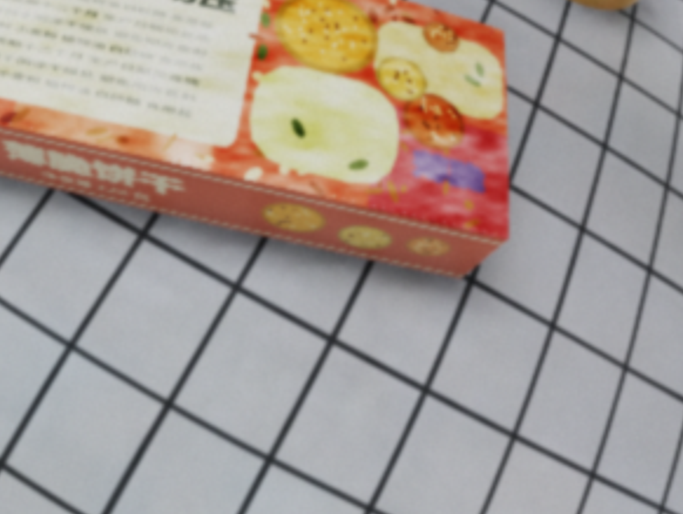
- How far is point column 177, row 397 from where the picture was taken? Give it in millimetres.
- 230mm.
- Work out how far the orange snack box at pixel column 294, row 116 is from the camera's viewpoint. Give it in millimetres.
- 228mm.
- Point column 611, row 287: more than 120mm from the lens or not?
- Yes.
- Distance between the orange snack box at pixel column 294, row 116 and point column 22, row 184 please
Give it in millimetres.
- 104mm.
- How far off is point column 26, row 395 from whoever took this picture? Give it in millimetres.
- 216mm.
